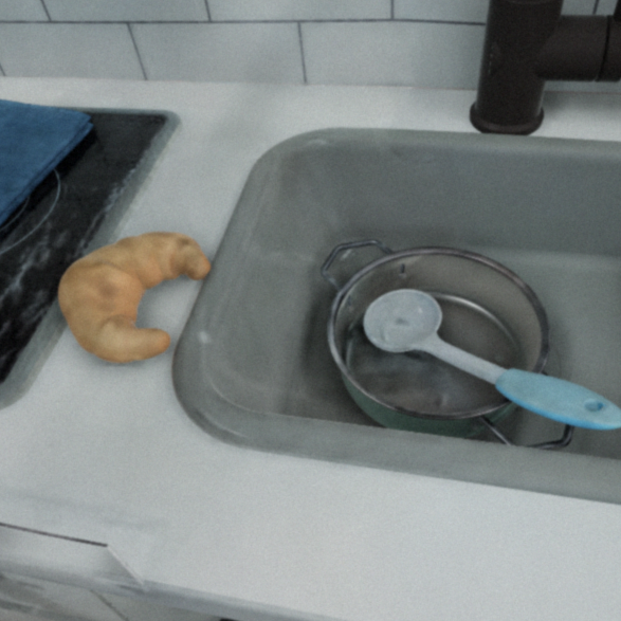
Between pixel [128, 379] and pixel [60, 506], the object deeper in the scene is pixel [128, 379].
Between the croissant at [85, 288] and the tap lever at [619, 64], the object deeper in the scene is the tap lever.
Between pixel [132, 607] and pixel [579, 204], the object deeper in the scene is pixel [579, 204].
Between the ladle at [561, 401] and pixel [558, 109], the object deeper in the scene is pixel [558, 109].
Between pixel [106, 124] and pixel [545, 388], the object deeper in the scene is pixel [106, 124].
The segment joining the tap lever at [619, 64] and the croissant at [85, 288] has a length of 24.7 cm.
